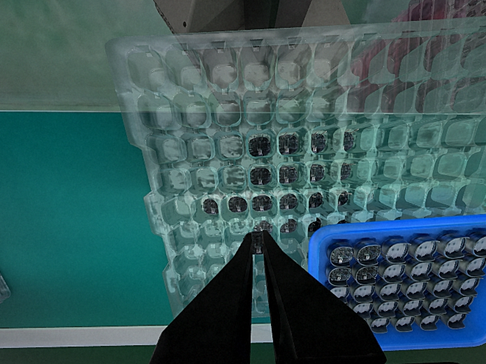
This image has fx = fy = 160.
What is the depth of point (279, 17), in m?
0.34
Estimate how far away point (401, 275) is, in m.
0.18
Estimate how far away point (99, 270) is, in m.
0.21
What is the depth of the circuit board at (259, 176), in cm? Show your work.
Actual size ≈ 2.4 cm
Edges: (250, 176), (270, 176)
Apparent size = 270 − 250 = 20 px
Depth = focal length × actual size / apparent size = 160 × 2.4 / 20 = 19.2 cm
